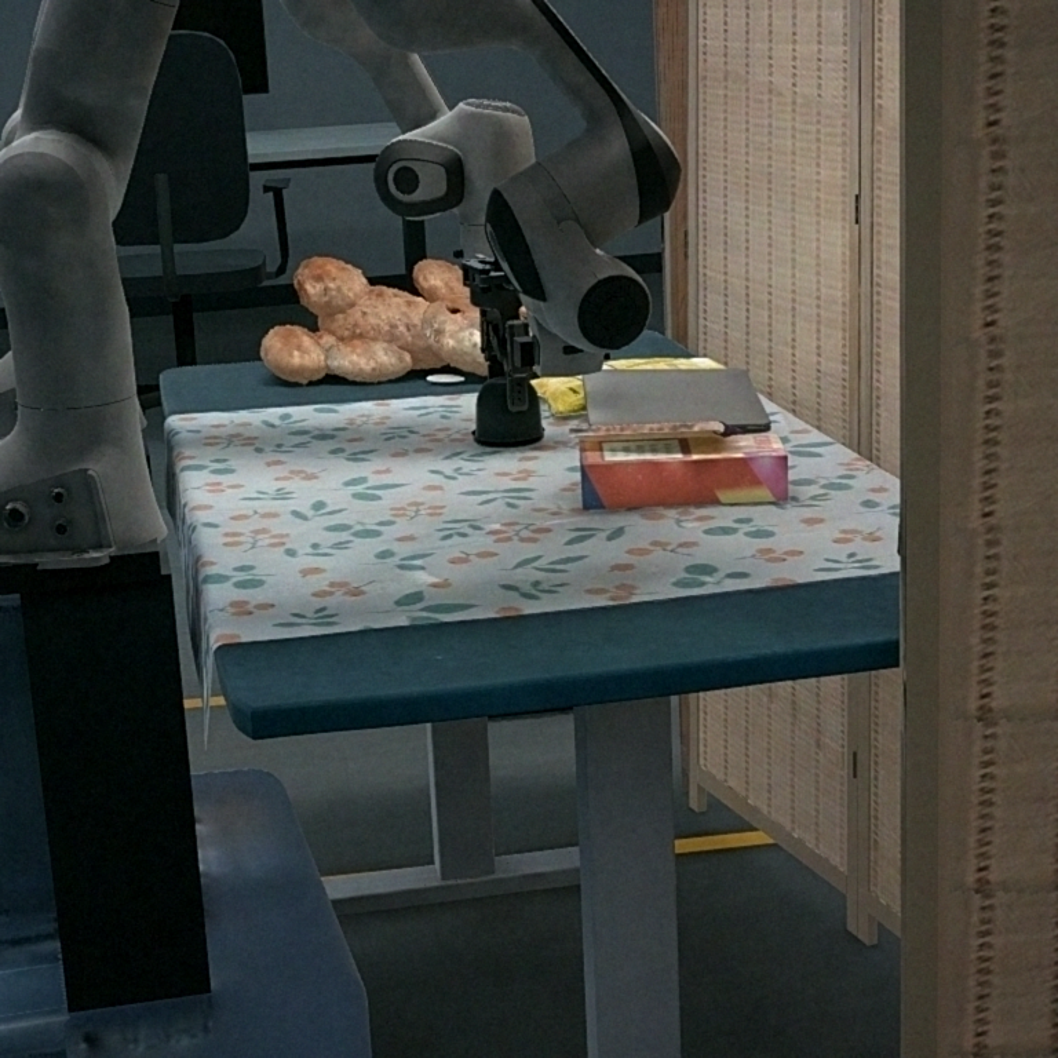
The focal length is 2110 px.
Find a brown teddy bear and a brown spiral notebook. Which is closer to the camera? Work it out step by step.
Brown teddy bear: pixel (346, 312), depth ≈ 283.8 cm
Brown spiral notebook: pixel (696, 431), depth ≈ 213.1 cm
Comparison: 213.1 < 283.8
Answer: brown spiral notebook
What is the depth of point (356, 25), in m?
2.33
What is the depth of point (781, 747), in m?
2.96
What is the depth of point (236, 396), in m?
2.74
